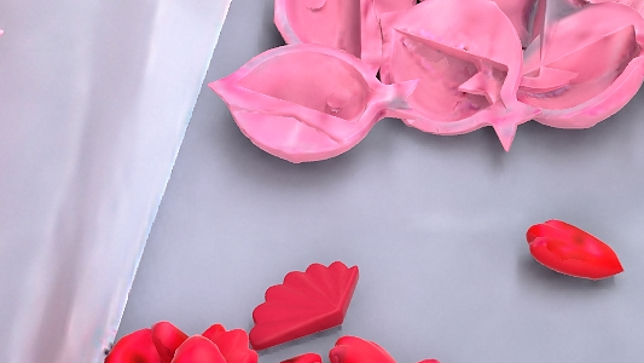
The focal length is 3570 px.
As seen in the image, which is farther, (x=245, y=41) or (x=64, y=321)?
(x=245, y=41)

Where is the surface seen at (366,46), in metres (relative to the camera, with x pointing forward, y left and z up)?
(0.769, -0.010, 0.029)

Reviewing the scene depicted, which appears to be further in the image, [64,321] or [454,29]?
[454,29]

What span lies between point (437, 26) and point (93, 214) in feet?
0.29

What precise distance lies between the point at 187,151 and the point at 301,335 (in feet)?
0.20

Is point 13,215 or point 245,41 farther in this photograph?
point 245,41

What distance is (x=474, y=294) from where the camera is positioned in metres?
0.73

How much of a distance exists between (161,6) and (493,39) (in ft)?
0.25

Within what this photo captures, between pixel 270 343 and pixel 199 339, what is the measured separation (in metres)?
0.02

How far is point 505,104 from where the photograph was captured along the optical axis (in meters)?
0.75

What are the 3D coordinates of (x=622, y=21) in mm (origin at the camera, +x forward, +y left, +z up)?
(759, -64, 34)

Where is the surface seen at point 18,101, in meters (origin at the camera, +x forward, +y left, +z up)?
(0.750, 0.064, 0.017)

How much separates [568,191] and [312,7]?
7.4 centimetres

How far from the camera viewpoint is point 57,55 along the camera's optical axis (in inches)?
30.07

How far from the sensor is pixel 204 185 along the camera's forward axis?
75.6 cm

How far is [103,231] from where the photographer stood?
73.3 centimetres

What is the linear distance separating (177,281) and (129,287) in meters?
0.01

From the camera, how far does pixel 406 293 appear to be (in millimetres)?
733

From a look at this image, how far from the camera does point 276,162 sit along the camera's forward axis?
2.493ft

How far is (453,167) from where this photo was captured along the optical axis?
2.484 feet

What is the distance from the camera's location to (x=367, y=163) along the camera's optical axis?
0.76 metres
